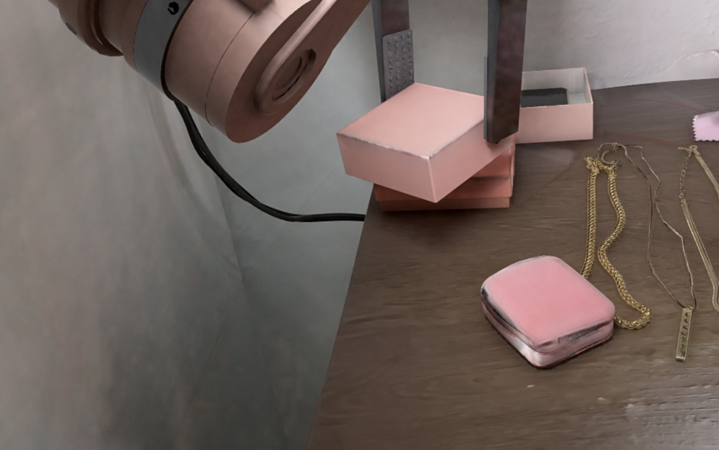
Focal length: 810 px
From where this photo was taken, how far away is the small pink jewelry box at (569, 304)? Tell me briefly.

The depth is 41.0 centimeters.

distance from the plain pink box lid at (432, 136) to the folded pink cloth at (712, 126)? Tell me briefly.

About 24.5 centimeters apart.

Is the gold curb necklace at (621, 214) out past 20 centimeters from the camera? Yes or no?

yes

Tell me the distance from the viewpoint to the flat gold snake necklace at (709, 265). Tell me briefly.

45.4 centimeters from the camera.

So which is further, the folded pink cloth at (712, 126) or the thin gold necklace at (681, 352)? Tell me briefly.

The folded pink cloth, I'd say.

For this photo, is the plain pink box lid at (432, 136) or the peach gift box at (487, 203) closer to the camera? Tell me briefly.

The plain pink box lid, it seems.

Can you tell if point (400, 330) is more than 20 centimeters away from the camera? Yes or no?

yes

